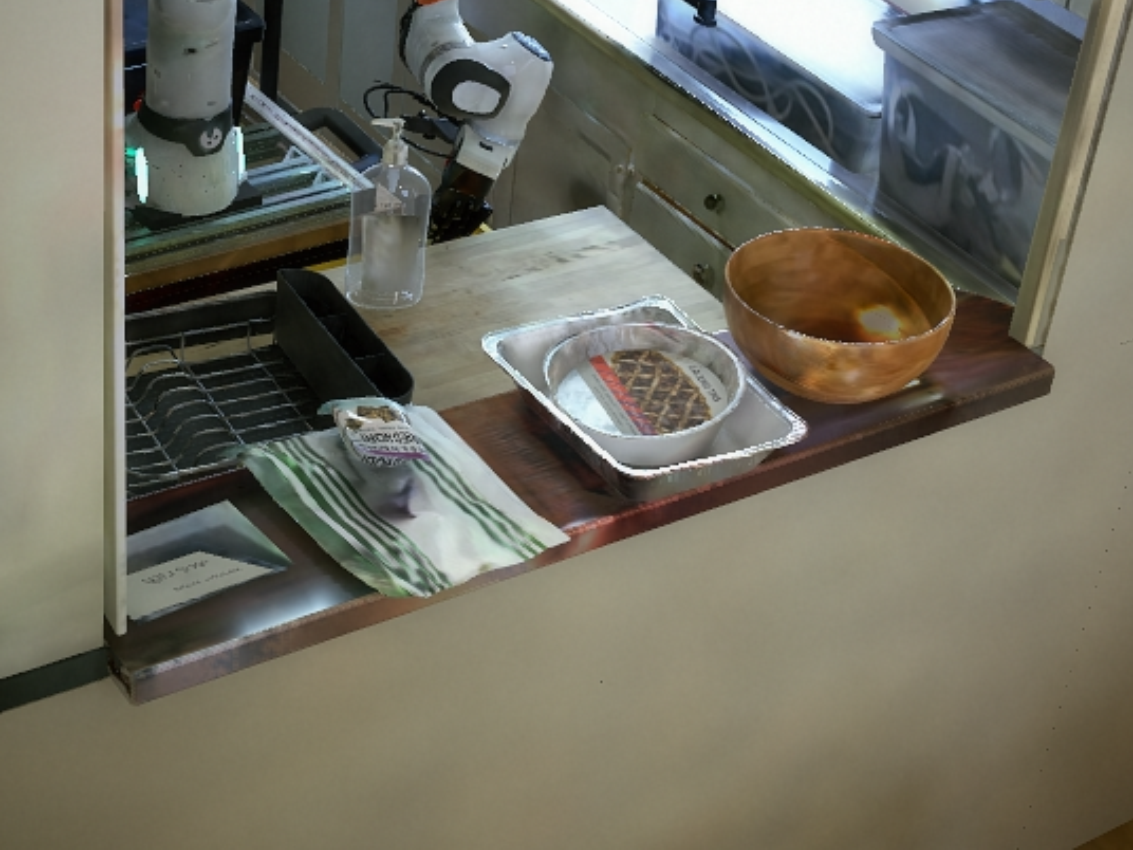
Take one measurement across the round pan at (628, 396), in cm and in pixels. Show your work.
Real size ~ 22.0 cm
Opposite edges: (552, 393), (743, 393)
Size in pixels = 743 - 552 = 191 px
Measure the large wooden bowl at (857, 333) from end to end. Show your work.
Real size ~ 27.8 cm
Opposite edges: (725, 316), (953, 316)
Size in pixels = 953 - 725 = 228 px
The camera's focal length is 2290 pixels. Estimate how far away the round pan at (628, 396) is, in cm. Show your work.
Distance from the camera = focal length * real size / size in pixels = 2290 * 22.0 / 191 = 263.8 cm
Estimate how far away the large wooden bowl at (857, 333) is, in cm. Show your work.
Distance from the camera = focal length * real size / size in pixels = 2290 * 27.8 / 228 = 279.2 cm
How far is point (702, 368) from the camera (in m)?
2.646
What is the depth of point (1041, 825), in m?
3.559
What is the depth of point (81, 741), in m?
2.215
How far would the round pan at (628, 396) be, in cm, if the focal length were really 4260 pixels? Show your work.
Distance from the camera = focal length * real size / size in pixels = 4260 * 22.0 / 191 = 490.7 cm
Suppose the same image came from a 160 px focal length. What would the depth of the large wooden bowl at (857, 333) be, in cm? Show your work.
Distance from the camera = focal length * real size / size in pixels = 160 * 27.8 / 228 = 19.5 cm
